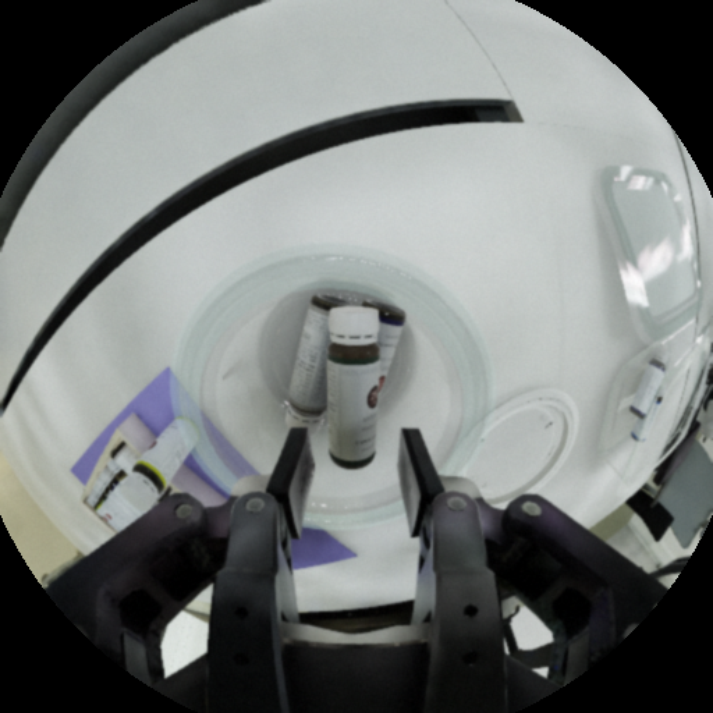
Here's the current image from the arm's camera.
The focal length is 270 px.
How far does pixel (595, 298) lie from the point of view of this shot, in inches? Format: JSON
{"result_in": 5.8}
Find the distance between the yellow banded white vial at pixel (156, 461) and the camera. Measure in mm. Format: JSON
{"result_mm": 121}
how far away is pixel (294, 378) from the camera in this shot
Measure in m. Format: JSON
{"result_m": 0.140}
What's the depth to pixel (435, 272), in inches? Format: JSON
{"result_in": 5.6}
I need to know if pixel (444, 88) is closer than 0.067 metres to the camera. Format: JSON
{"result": false}
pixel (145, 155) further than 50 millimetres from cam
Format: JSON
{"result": true}
